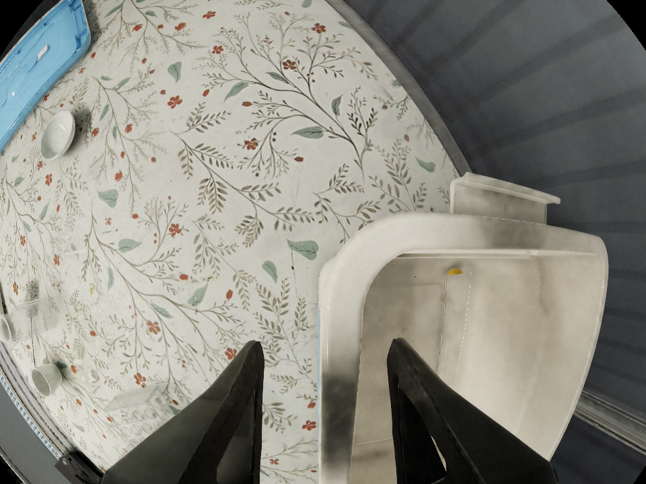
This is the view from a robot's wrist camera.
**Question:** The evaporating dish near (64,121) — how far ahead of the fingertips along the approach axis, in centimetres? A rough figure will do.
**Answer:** 18 cm

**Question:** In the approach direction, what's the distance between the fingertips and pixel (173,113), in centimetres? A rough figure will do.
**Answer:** 21 cm

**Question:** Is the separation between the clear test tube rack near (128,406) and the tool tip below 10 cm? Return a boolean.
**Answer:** false

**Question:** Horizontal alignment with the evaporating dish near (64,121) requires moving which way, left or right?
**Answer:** left

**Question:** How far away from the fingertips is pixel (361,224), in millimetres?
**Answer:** 181 mm

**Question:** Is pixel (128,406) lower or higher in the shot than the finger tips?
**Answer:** lower

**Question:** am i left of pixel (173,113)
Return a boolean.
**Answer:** false

